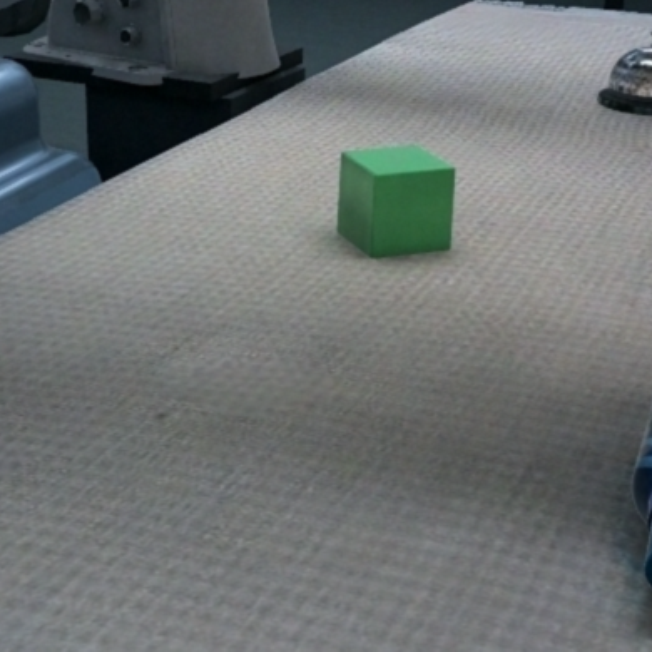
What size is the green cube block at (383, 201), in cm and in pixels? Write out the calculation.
True size ≈ 7.0 cm
Edges: (338, 199), (452, 205)
Size in the image = sqrt((452 - 338)^2 + (205 - 199)^2) = 114 px
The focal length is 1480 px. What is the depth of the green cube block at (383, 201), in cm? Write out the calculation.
Distance from the camera = focal length * true size / size in the image = 1480 * 7.0 / 114 = 90.9 cm
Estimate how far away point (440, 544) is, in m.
0.54
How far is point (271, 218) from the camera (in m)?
0.90
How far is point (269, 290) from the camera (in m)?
0.79
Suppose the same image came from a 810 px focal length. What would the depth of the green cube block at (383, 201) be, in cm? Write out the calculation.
Distance from the camera = focal length * true size / size in the image = 810 * 7.0 / 114 = 49.7 cm
